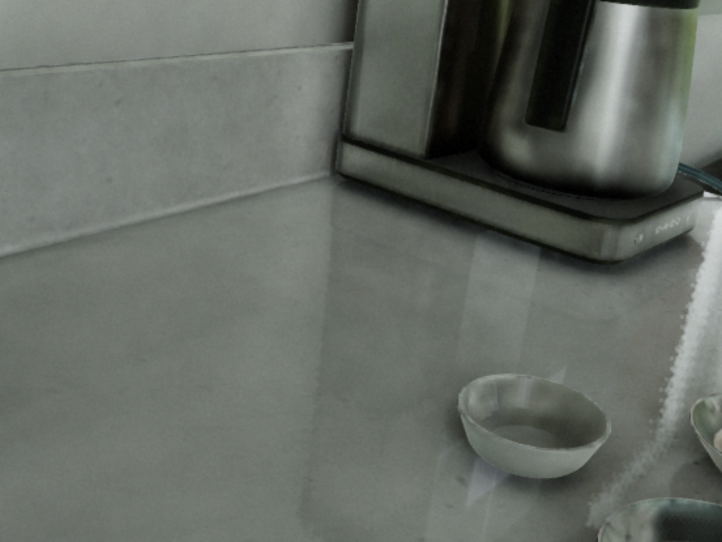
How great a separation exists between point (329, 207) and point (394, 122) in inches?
3.30

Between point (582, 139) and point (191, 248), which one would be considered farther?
point (582, 139)

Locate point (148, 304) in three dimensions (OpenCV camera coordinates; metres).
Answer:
(-0.118, 0.019, 0.545)

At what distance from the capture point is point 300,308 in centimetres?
56.4

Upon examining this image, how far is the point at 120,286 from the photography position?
564 mm

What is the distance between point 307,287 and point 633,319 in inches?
8.01

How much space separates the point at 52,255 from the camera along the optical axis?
59.6 cm

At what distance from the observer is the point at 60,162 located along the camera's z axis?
0.599 m

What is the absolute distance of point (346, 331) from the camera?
543mm

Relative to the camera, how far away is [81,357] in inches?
18.88

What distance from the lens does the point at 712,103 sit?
1.707 meters

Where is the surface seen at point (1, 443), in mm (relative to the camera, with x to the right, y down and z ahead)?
(-147, 71, 403)

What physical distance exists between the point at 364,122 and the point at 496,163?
0.112 m

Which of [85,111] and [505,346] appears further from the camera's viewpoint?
[85,111]

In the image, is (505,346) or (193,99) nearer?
(505,346)

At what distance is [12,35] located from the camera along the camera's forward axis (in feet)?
1.873

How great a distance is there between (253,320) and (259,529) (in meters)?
0.189
